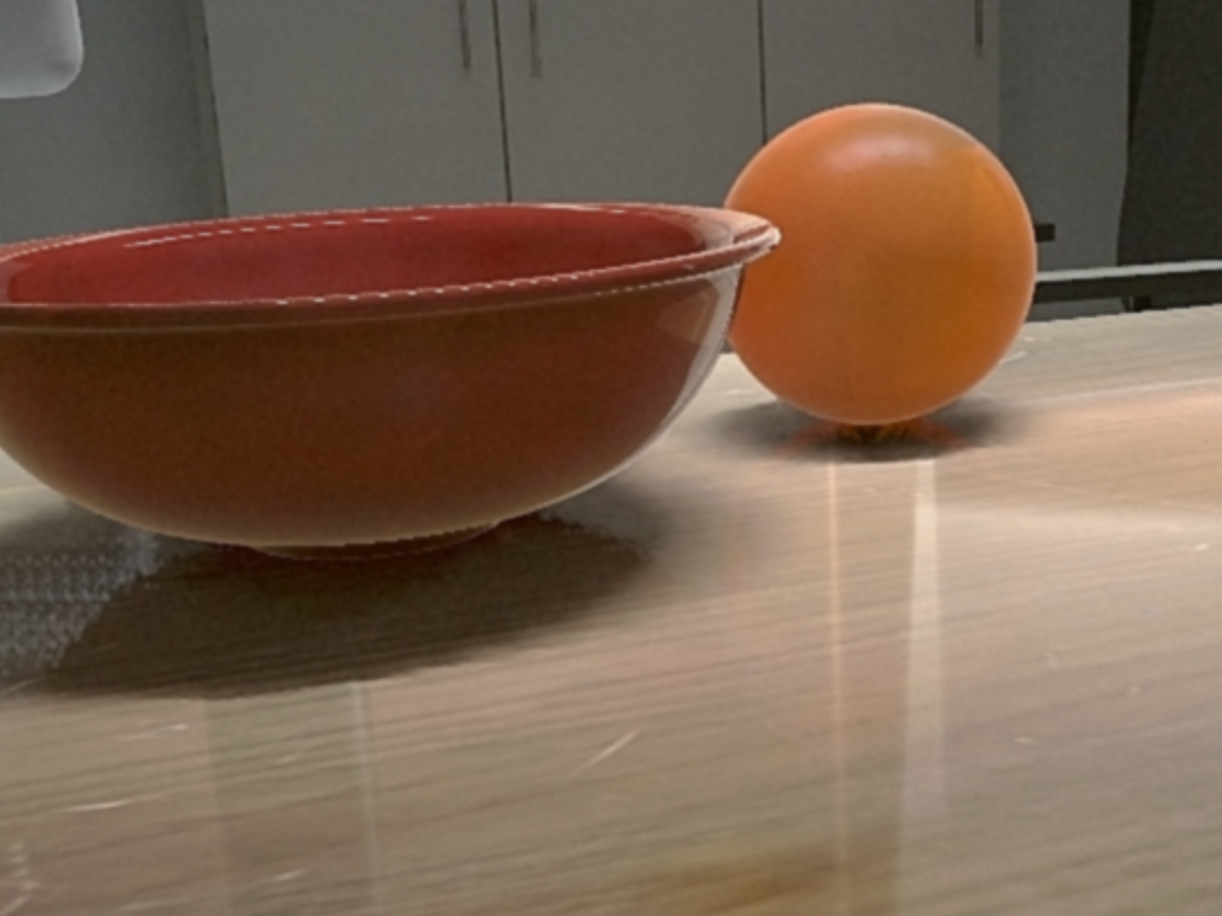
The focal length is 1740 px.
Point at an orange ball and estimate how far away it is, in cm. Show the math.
Location: (866, 311)
Opposite edges: (874, 105), (886, 422)
Apparent size = √((886 - 874)² + (422 - 105)²) = 317 px
True size ≈ 7.1 cm
Depth = focal length · true size / apparent size = 1740 · 7.1 / 317 = 39.0 cm
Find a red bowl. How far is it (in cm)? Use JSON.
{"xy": [140, 384], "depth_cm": 26.4}
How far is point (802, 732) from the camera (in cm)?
23.0
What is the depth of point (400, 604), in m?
0.293
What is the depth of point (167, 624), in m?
0.287
